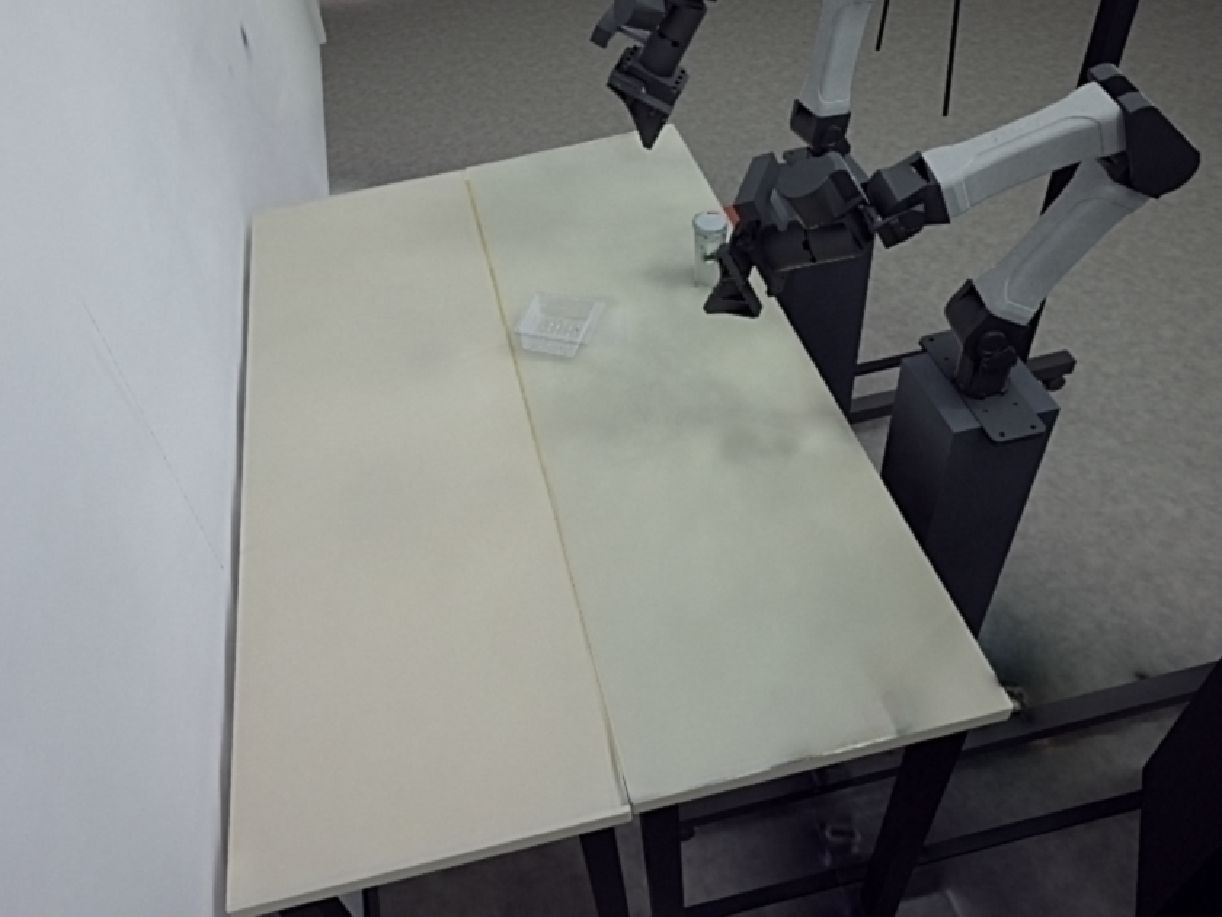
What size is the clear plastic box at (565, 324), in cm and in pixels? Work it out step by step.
True span ≈ 11.6 cm
Edge pixels: (521, 318), (594, 329)
Span in the image = √((594 - 521)² + (329 - 318)²) = 74 px
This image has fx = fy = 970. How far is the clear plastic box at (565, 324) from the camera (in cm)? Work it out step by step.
Distance from the camera = focal length × true span / span in the image = 970 × 11.6 / 74 = 152.1 cm
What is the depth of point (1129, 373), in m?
2.300
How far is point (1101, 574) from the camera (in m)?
1.936
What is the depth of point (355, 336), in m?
1.549
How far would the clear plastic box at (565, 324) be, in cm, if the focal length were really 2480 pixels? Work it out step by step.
Distance from the camera = focal length × true span / span in the image = 2480 × 11.6 / 74 = 388.8 cm
